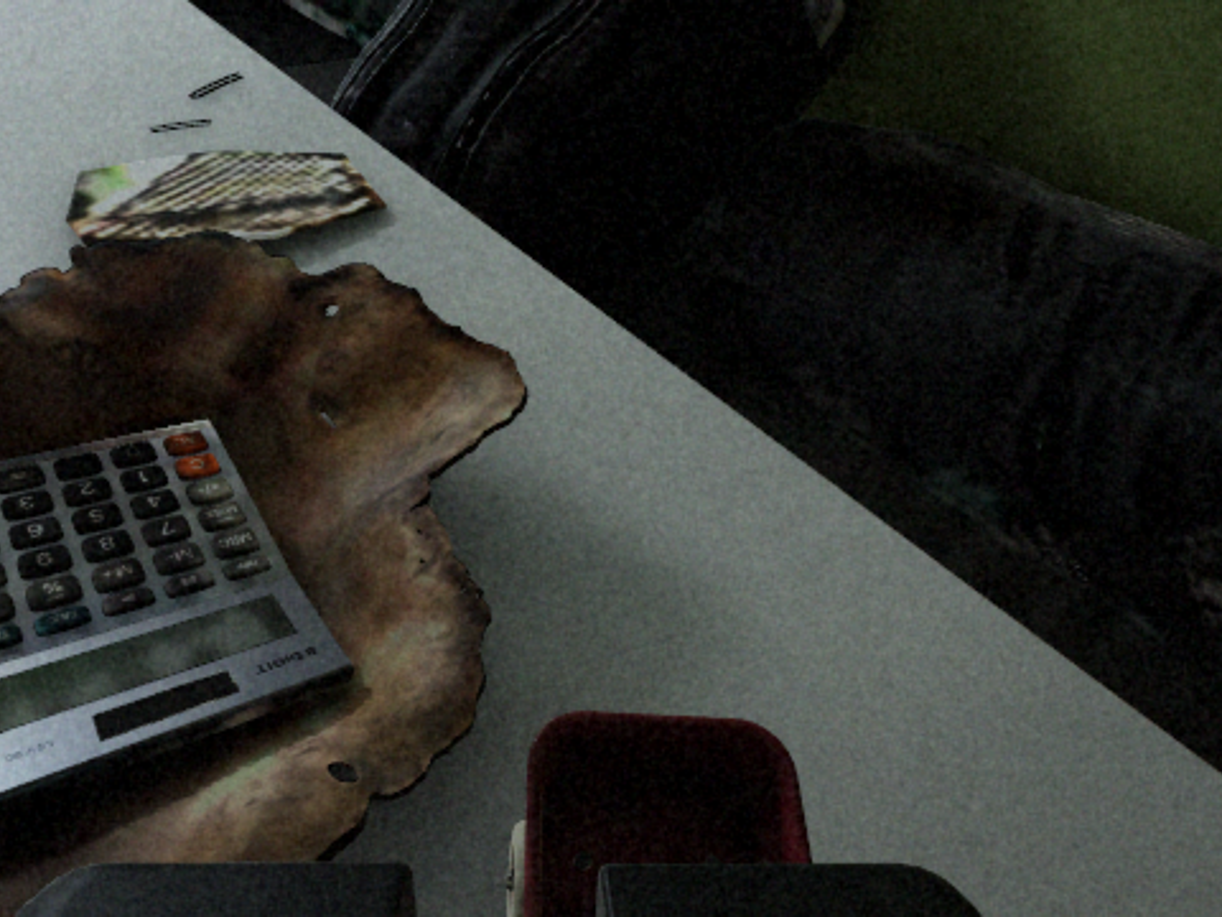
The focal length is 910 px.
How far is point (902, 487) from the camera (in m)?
0.733
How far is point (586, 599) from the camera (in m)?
0.338
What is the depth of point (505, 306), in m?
0.490
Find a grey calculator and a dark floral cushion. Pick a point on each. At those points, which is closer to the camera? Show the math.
Grey calculator: at (176, 576), depth: about 29.0 cm
Dark floral cushion: at (963, 334), depth: about 71.6 cm
Comparison: 29.0 < 71.6
Answer: grey calculator
